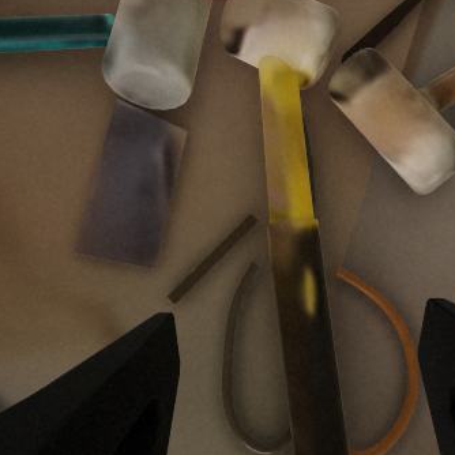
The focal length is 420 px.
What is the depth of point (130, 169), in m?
0.25
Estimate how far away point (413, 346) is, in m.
0.23
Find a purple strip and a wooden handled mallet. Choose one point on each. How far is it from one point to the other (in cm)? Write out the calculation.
Purple strip: at (138, 162), depth ≈ 25.1 cm
Wooden handled mallet: at (436, 149), depth ≈ 22.3 cm
Difference across the image ≈ 16.6 cm
Depth difference = 25.1 - 22.3 = 2.8 cm
Total distance = sqrt(difference across the image^2 + depth difference^2) = sqrt(16.6^2 + 2.8^2) = 16.8 cm
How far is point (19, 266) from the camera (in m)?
0.24
